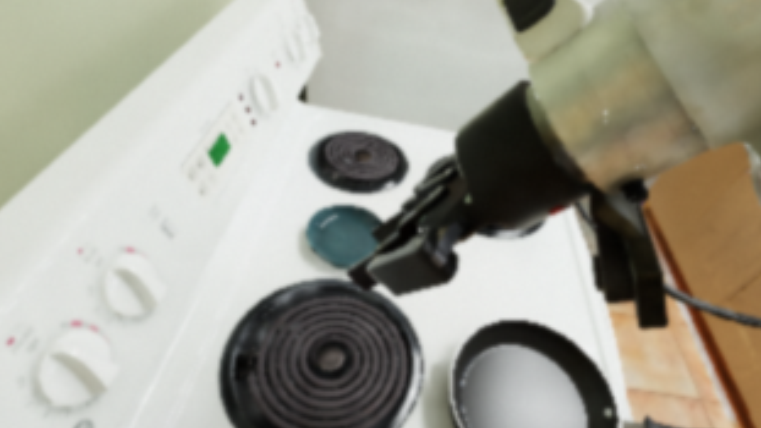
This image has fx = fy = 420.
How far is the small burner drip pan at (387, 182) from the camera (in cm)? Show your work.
Actual size: about 19.1 cm
Opposite edges: (308, 162), (408, 162)
Apparent size = 408 - 308 = 100 px
Distance = focal length * actual size / apparent size = 420 * 19.1 / 100 = 80.2 cm
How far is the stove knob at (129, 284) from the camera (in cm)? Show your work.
Actual size: about 5.1 cm
Opposite edges: (115, 256), (143, 312)
Apparent size = sqrt((143 - 115)^2 + (312 - 256)^2) = 63 px
Distance = focal length * actual size / apparent size = 420 * 5.1 / 63 = 34.0 cm
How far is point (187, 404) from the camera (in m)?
0.465
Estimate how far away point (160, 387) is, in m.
0.466
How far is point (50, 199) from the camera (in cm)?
31.8
